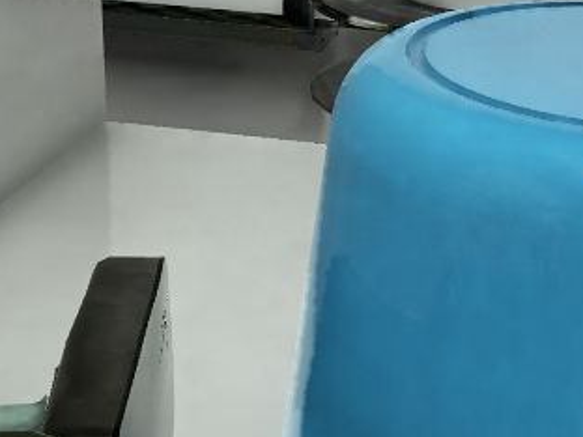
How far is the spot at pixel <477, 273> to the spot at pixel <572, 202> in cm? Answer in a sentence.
The straight-line distance between the spot at pixel <477, 273> and the spot at pixel <572, 202> is 1.0 cm.

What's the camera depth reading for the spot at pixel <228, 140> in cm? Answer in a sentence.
Relative to the camera, the spot at pixel <228, 140> sits at a depth of 36.3 cm.

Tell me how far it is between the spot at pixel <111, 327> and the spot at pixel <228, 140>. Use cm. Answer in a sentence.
From the spot at pixel <111, 327> to the spot at pixel <228, 140> it is 23.2 cm.

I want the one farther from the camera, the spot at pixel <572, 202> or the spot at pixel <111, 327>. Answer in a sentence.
Measured from the camera, the farther of the spot at pixel <572, 202> and the spot at pixel <111, 327> is the spot at pixel <111, 327>.

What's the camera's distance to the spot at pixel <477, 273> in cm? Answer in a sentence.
The spot at pixel <477, 273> sits 11.3 cm from the camera.

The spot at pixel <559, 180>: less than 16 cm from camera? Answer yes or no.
Yes.

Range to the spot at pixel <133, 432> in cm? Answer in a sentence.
In this image, the depth of the spot at pixel <133, 432> is roughly 12.4 cm.

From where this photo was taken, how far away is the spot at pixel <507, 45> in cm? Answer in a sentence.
In this image, the depth of the spot at pixel <507, 45> is roughly 13.4 cm.

